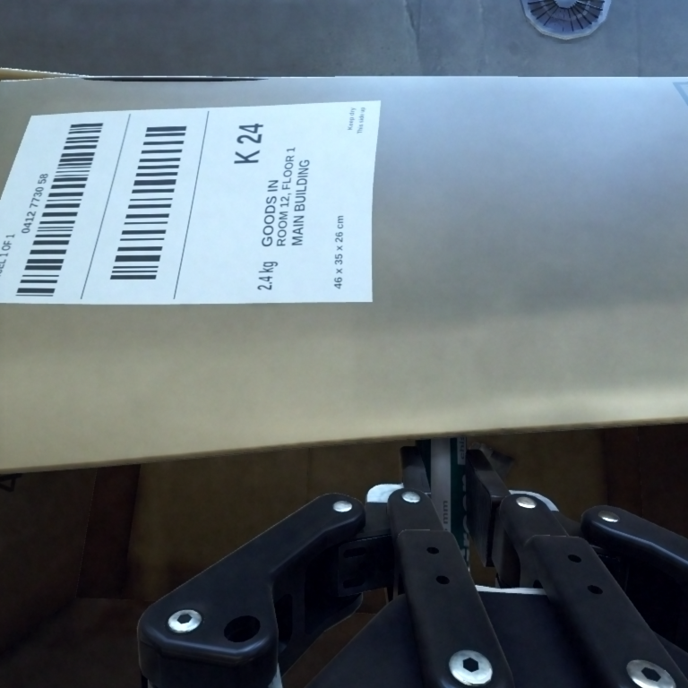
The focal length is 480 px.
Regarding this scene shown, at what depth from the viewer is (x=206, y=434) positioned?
15.6 centimetres

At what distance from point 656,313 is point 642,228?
4.0 centimetres

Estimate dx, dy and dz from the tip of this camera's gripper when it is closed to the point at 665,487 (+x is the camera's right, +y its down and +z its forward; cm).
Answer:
(19.8, 5.8, 17.4)

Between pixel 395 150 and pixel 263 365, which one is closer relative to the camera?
pixel 263 365

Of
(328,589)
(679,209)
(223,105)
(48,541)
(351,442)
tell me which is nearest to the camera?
(328,589)

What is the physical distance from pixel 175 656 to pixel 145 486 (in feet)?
1.394

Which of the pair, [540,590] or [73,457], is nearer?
[540,590]

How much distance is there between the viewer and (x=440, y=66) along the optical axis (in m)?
1.356

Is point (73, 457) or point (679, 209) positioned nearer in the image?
point (73, 457)

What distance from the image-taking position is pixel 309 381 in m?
0.161

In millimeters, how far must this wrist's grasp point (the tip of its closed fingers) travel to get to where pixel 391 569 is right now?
55

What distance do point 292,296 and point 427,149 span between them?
9.4 centimetres

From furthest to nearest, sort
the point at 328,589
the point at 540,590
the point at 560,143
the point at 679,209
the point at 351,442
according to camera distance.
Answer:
the point at 560,143 > the point at 679,209 > the point at 351,442 > the point at 328,589 > the point at 540,590

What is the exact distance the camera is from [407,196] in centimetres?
19.6

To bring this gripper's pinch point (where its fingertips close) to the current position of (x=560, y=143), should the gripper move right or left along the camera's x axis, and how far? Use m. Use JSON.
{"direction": "right", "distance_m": 0.061}

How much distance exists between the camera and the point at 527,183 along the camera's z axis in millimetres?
197

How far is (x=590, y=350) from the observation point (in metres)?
0.158

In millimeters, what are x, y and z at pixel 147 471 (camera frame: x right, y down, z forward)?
(-189, 123, 458)

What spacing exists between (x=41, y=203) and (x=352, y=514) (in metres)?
0.190

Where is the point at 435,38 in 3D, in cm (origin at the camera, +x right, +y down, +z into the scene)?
(26.5, -88.0, 137.3)

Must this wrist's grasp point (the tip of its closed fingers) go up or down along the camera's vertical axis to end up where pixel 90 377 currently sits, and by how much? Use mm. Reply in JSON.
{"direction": "up", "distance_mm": 34}

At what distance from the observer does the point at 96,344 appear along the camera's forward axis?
17.5 centimetres

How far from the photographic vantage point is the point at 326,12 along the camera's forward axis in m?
1.403

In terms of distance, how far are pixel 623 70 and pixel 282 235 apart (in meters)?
1.572

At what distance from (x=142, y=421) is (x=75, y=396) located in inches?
1.10

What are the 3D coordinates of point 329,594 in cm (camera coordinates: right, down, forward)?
(-0.4, 6.1, 11.7)

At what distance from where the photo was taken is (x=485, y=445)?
44.2cm
